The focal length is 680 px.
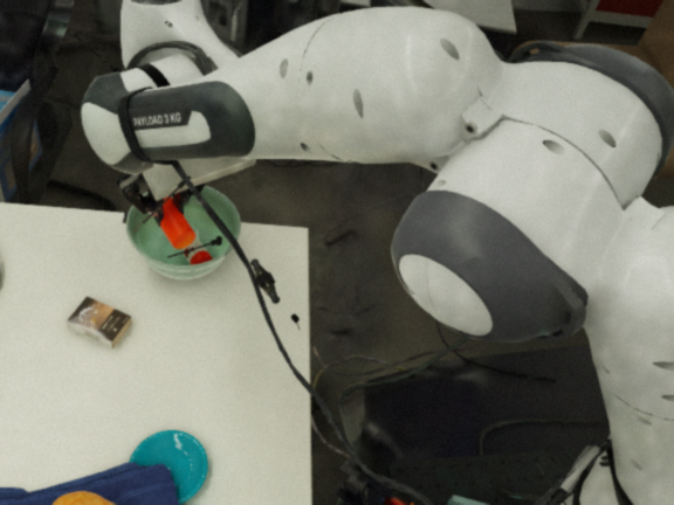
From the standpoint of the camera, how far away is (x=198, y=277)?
40.88 inches

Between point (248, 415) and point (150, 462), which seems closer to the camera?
point (150, 462)

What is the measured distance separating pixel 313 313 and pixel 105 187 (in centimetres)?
79.3

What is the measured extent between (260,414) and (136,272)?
11.76 inches

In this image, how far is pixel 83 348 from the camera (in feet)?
3.046

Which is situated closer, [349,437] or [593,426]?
[349,437]

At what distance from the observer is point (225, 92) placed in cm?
50.2

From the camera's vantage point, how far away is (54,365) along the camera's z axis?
905 millimetres

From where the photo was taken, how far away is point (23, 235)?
1.031 metres

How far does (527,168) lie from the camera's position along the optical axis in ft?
1.286

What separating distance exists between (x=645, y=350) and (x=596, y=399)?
727 millimetres

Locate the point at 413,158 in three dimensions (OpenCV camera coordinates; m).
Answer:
(0.051, -0.063, 0.455)

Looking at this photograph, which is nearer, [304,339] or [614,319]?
[614,319]

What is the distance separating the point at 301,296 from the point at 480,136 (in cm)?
65.6

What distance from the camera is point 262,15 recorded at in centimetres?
256.0

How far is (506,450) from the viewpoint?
0.994 metres

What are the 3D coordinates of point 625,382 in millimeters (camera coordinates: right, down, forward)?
(182, 83, 439)
